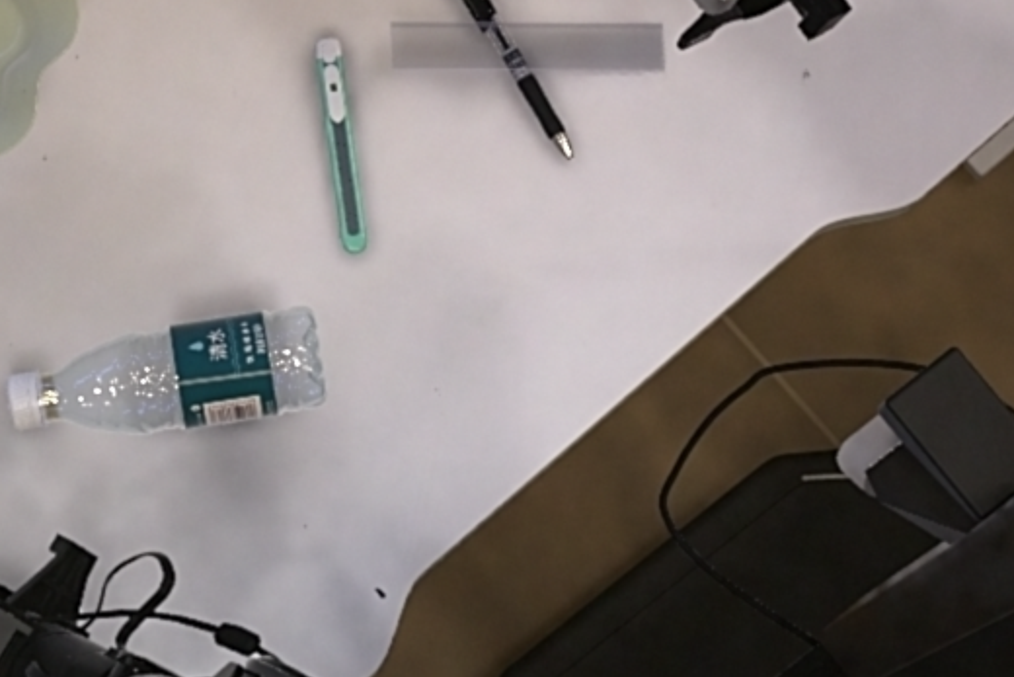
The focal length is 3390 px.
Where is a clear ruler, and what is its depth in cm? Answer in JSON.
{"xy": [543, 53], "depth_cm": 195.6}
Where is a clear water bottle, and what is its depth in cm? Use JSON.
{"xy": [195, 395], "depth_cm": 188.2}
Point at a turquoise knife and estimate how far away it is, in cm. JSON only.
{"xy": [326, 61], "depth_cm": 195.2}
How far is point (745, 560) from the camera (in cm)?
255.3
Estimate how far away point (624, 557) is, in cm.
267.8
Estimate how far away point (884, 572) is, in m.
2.553
